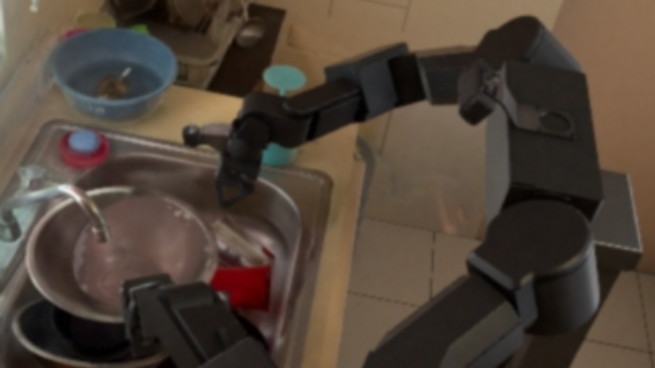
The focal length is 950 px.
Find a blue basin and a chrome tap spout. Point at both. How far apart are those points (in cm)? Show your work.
Blue basin: pixel (65, 67), depth ~ 184.3 cm
Chrome tap spout: pixel (88, 205), depth ~ 133.4 cm
Gap across the image ~ 29.3 cm
Depth gap = 184.3 - 133.4 = 50.9 cm
Distance = sqrt(gap across the image**2 + depth gap**2) = sqrt(29.3**2 + 50.9**2) = 58.7 cm
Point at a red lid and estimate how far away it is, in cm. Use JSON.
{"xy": [103, 153], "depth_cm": 173.3}
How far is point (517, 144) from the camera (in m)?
1.164
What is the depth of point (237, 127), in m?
1.546
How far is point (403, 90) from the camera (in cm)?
166.9
